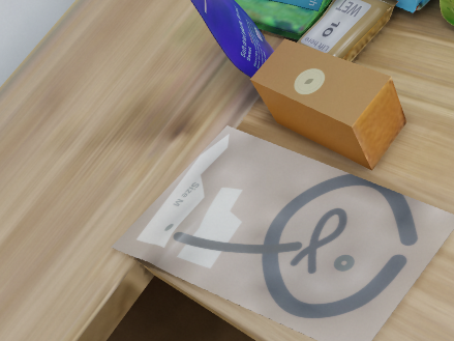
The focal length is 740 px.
Exceeds 37 cm in width: the flat printed sheet at (264, 201)?
A. No
B. Yes
-> A.
Could you work out the distance between the brown packet at (363, 10) and the small orange box at (314, 94)?
A. 16.3 cm
B. 27.8 cm
C. 9.5 cm
-> A.
How big is the small orange box at (314, 94) along its longest side?
A. 2.9 cm
B. 9.1 cm
C. 16.2 cm
D. 5.1 cm
-> C.
